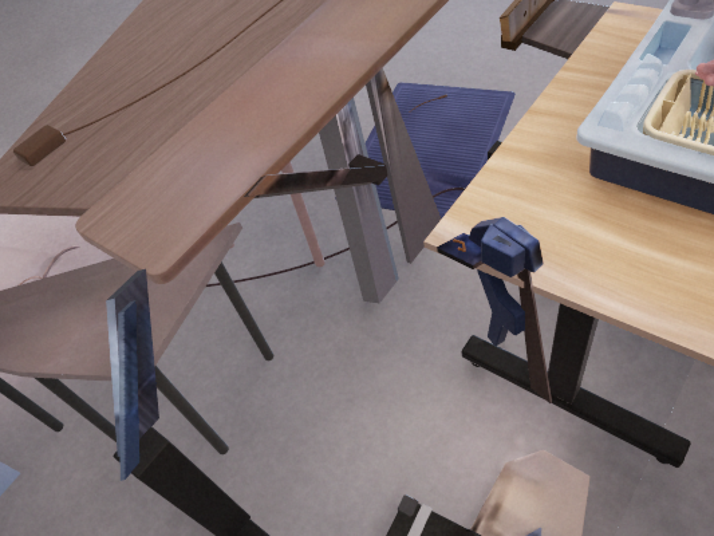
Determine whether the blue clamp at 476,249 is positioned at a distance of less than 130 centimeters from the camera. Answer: yep
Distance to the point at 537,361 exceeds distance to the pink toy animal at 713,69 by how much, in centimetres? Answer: 11.8 centimeters
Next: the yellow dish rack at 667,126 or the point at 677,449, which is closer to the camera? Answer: the yellow dish rack at 667,126
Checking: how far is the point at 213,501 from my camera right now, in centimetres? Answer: 109.8 centimeters
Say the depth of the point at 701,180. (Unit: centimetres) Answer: 66.6 centimeters
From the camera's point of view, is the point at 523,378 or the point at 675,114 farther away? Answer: the point at 523,378
